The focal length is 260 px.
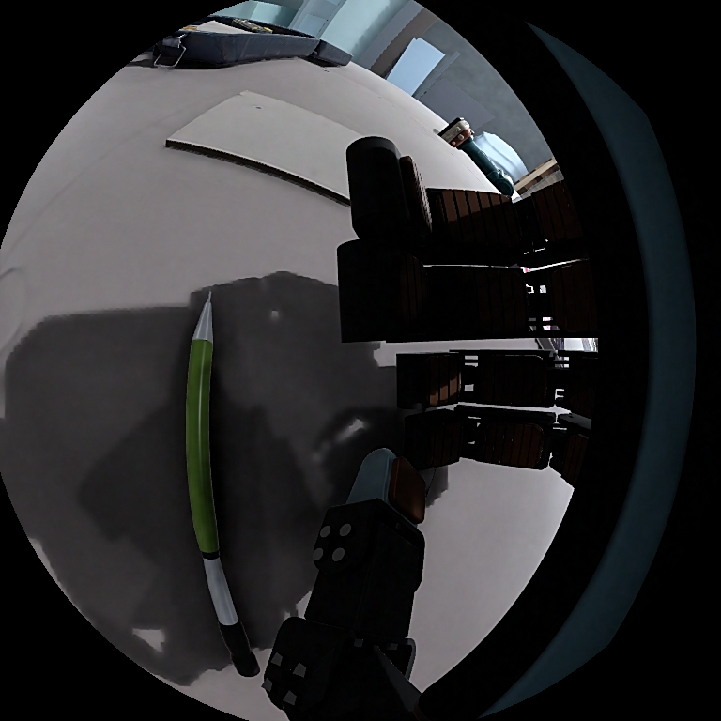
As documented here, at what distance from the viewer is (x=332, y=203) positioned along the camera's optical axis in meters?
0.126

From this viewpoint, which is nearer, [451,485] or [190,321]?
[190,321]

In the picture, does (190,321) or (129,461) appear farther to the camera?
(190,321)

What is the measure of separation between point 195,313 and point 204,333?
1.4 cm

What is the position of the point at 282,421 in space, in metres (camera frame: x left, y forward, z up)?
(0.027, 0.084, -0.021)

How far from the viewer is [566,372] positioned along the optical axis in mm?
73

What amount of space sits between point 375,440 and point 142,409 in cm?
8.6

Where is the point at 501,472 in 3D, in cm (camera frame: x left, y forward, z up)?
(-9.1, 14.0, -7.2)

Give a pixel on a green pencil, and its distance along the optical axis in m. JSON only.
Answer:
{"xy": [193, 434], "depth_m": 0.061}

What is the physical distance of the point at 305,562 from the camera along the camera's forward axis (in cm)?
7.2

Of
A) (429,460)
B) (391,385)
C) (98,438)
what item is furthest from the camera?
(391,385)

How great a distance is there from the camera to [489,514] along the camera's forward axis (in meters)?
0.125

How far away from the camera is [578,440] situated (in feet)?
0.197

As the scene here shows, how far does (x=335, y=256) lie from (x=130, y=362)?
0.097 metres

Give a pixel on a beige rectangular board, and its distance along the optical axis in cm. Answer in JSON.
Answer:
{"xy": [314, 136], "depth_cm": 13.1}

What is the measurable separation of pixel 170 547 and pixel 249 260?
10.9 cm

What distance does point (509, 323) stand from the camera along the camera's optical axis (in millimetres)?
62

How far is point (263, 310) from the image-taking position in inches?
3.57

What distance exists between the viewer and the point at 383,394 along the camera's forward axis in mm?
108
